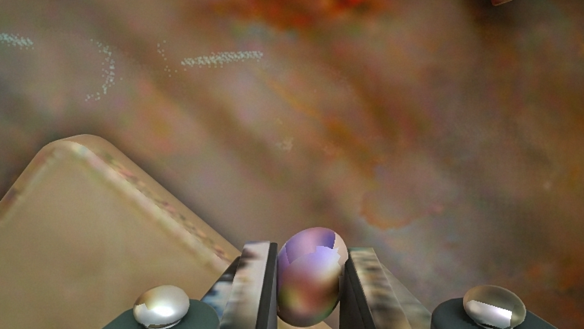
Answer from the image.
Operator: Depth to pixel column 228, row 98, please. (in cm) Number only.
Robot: 13.5
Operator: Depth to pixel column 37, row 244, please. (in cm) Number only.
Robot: 12.9
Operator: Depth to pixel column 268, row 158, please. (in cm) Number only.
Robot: 13.9
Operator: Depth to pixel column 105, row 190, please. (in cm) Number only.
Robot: 12.5
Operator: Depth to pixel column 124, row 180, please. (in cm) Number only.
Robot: 12.5
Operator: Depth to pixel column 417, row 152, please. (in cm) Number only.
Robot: 13.7
